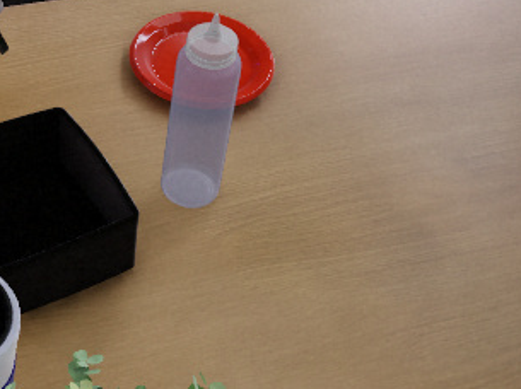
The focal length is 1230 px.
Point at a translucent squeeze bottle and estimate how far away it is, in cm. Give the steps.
Pixel: (205, 98)
Edges: (167, 123), (228, 133)
Size in the image = sqrt((228 - 167)**2 + (133 - 123)**2) = 62 px
Actual size ~ 5.0 cm
Distance = focal length * actual size / size in the image = 1230 * 5.0 / 62 = 99.2 cm
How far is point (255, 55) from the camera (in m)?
1.170
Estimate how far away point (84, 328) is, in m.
0.942
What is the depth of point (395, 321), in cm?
97.2
